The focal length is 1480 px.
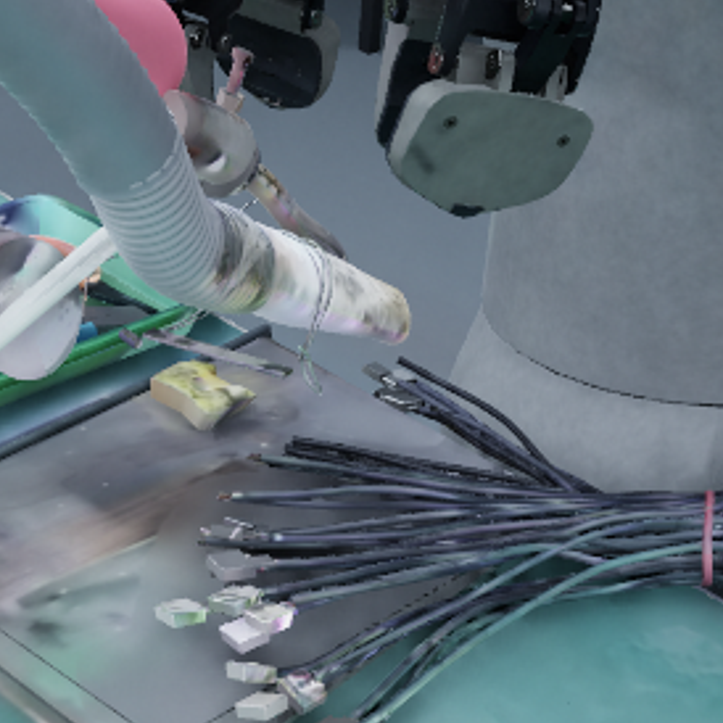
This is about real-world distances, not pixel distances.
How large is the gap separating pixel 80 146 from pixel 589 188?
363 mm

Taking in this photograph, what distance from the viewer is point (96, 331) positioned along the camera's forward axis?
30.13 inches

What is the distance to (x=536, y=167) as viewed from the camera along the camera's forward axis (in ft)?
1.56

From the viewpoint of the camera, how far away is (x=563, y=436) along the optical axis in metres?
0.80

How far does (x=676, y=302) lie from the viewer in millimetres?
754

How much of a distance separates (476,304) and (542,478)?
1.79 m

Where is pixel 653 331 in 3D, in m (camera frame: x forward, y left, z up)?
(0.762, -0.148, 0.015)

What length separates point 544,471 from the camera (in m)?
0.69

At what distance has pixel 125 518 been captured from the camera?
0.64 m

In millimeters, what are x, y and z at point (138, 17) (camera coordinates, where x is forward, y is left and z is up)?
(506, 74, 113)

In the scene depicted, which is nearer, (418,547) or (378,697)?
(378,697)

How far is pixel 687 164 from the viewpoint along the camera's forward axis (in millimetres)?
725

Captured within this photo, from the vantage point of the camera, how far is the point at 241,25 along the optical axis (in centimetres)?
69.5

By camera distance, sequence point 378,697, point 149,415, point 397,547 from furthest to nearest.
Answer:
point 149,415 > point 397,547 > point 378,697

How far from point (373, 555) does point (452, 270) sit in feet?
6.48

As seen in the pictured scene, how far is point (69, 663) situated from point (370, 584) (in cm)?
12.1

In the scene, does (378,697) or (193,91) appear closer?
(378,697)
